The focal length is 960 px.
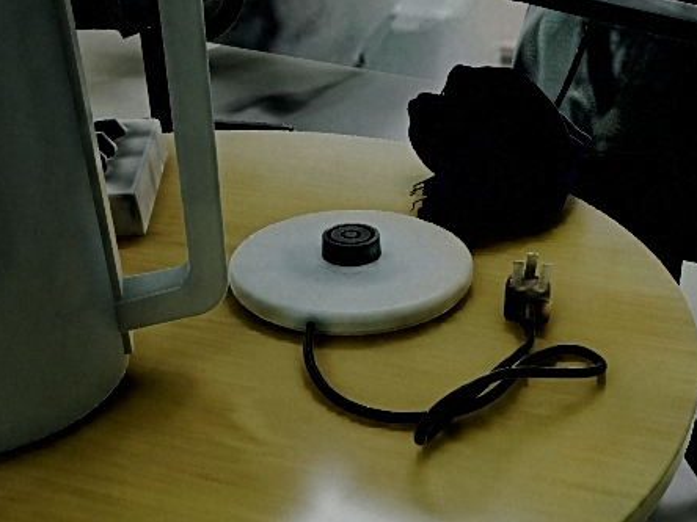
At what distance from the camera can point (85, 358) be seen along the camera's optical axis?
450 millimetres

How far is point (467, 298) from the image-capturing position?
0.559 m

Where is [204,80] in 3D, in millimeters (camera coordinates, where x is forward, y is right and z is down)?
(435, -63, -79)

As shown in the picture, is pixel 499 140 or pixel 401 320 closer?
pixel 401 320

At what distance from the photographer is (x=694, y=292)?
6.554ft

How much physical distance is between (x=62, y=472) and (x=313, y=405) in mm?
118

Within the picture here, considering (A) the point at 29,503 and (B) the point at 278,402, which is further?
(B) the point at 278,402

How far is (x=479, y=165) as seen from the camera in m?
0.680

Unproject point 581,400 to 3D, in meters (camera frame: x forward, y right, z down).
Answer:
(0.461, 0.115, 0.069)

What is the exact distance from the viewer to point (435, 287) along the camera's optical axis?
0.540m

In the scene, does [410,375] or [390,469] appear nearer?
[390,469]

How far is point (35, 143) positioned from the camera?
0.405 metres

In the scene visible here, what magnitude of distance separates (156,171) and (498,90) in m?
0.257

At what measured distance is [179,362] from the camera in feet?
1.655

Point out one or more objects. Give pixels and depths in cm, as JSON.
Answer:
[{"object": "black power cord", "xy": [531, 292], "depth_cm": 52.9}]

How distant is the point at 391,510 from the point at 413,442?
48 mm

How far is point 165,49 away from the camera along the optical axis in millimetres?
428

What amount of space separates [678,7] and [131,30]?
156.1 centimetres
